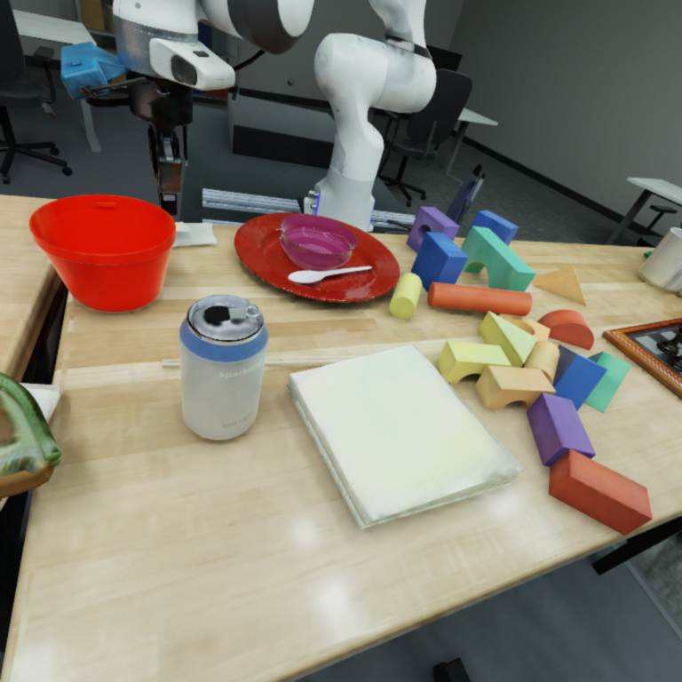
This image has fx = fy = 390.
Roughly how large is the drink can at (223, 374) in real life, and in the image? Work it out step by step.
Actual size ~ 12.5 cm
Opposite edges: (223, 294), (223, 439)
Size in pixels = 439 - 294 = 145 px
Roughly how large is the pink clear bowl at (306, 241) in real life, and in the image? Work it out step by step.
Actual size ~ 10.8 cm
Opposite edges: (281, 231), (351, 255)
Size in pixels = sqrt((351 - 281)**2 + (255 - 231)**2) = 74 px
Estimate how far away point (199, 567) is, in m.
0.272
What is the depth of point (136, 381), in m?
0.375
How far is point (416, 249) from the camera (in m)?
0.733
